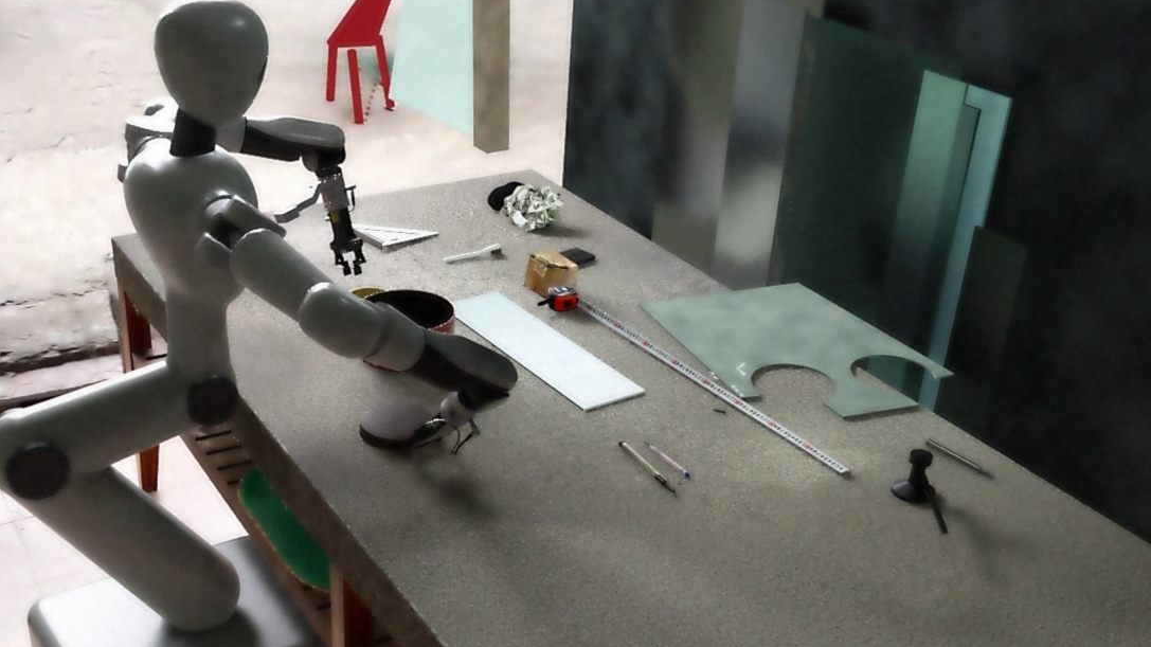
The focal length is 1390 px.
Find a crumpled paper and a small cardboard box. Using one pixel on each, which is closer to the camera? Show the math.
Crumpled paper: pixel (528, 209), depth ≈ 353.8 cm
Small cardboard box: pixel (556, 266), depth ≈ 315.4 cm
Comparison: 315.4 < 353.8
Answer: small cardboard box
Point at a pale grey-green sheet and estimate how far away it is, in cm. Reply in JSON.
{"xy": [798, 313], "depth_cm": 313.6}
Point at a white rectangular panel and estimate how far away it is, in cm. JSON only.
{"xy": [560, 366], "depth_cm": 288.6}
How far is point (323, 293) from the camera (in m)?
2.093
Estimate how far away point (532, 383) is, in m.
2.830
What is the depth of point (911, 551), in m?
2.347
